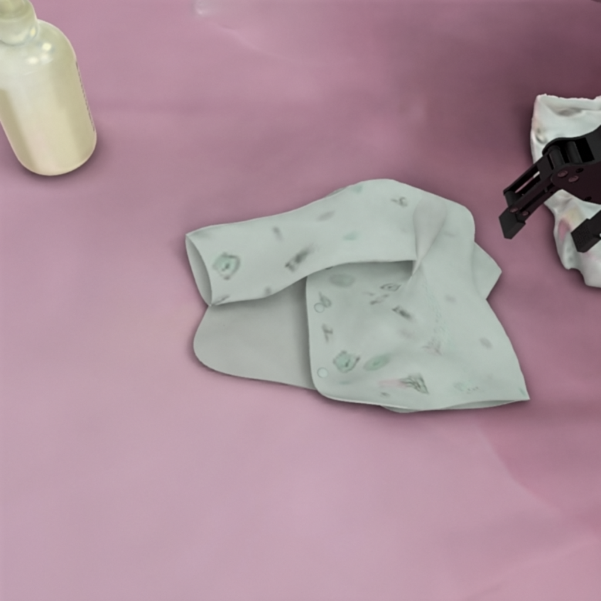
Prompt: distance from the cream pump bottle located at (50, 89) to pixel (174, 518)?
a. 33.4 cm
b. 16.9 cm
c. 8.5 cm
Response: a

Prompt: Of the two, the pale printed baby garment located at (423, 313) and pixel (387, 56), which is closest to the camera?
a. the pale printed baby garment located at (423, 313)
b. pixel (387, 56)
Response: a

Prompt: The cream pump bottle located at (50, 89) is how far from the camera?
a. 49.3 cm
b. 74.5 cm
Response: a

Prompt: At what distance from the camera does pixel (174, 518) appear?
a. 41.6 cm
b. 19.1 cm
Response: a

Prompt: Would you say pixel (402, 97) is behind pixel (59, 56), depth-wise, from the camera's view?
a. No
b. Yes
Response: b

Prompt: Less than 40 cm from the camera: is that where pixel (410, 22) is?
a. Yes
b. No
Response: b

Prompt: How far into the scene is pixel (207, 593), counting from the camera?
a. 70.4 cm
b. 39.3 cm
c. 21.9 cm
Response: b

Prompt: Range to pixel (564, 250)?
a. 52.5 cm
b. 24.3 cm
Response: a

